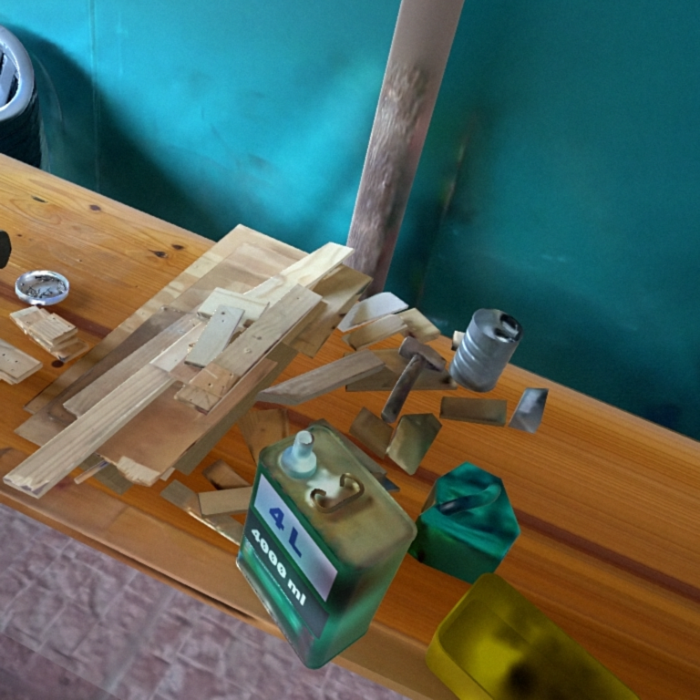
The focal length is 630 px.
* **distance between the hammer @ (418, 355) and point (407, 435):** 21.0 centimetres
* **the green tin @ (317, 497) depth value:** 68.9 centimetres
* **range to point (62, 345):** 105.2 centimetres
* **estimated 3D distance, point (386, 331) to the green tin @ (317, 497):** 64.9 centimetres
